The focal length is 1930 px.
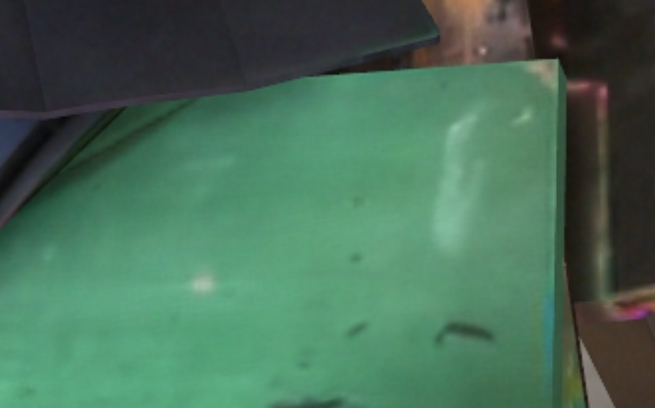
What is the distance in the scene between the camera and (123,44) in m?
0.431

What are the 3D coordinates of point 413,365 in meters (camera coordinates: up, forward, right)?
(-0.032, 0.385, 0.017)

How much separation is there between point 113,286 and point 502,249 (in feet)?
0.283

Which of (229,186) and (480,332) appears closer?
(480,332)

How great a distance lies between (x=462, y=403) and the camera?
1.237 ft

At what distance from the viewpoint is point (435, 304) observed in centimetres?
39.0

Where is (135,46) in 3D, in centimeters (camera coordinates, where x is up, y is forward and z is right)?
(3.5, 43.1, -4.3)

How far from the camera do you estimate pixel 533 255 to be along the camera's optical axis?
388 millimetres

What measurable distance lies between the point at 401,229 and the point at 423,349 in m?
0.029

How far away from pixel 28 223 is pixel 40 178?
0.011 meters

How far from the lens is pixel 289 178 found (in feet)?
1.369

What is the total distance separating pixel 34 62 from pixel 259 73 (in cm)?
5.0

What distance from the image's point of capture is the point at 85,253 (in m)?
0.425

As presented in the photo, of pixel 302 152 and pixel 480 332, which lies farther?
pixel 302 152

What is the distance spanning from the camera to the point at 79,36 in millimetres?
432

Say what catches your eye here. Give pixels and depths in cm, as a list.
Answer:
- black rubber strip [143,30]: 43.5 cm

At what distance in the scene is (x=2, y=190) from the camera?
436 millimetres
